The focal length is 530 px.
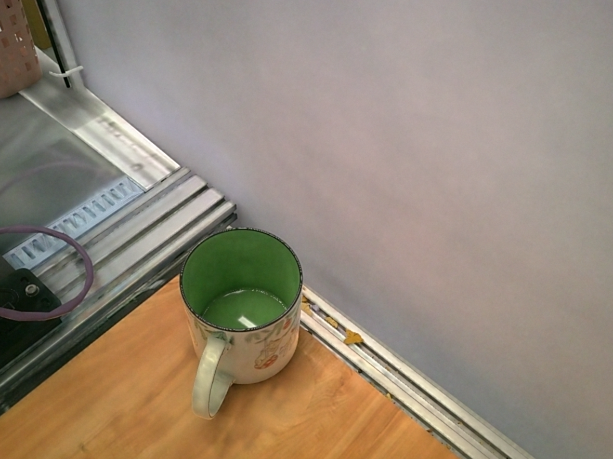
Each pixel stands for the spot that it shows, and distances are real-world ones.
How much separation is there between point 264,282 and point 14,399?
25.2 cm

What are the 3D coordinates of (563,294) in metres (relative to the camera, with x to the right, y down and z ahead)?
(0.183, 0.046, 0.377)

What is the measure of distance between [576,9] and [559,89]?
1.72 inches

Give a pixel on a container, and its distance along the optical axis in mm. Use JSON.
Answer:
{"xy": [227, 324], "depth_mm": 522}

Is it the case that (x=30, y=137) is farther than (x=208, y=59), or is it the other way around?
(x=30, y=137)

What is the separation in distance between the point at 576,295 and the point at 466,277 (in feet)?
0.29

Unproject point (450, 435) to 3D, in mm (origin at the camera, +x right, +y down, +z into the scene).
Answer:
(133, 191, 494)

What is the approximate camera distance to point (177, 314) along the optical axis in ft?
1.76

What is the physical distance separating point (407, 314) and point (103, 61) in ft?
1.54

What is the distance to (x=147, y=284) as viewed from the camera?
1.879ft

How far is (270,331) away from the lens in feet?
1.39

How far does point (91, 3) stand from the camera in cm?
58.3

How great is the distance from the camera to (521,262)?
1.267ft

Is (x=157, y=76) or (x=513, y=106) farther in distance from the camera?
(x=157, y=76)

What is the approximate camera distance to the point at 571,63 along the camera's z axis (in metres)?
0.28

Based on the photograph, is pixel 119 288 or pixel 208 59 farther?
pixel 119 288

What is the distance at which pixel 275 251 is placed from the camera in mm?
483

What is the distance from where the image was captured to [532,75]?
29.4 centimetres
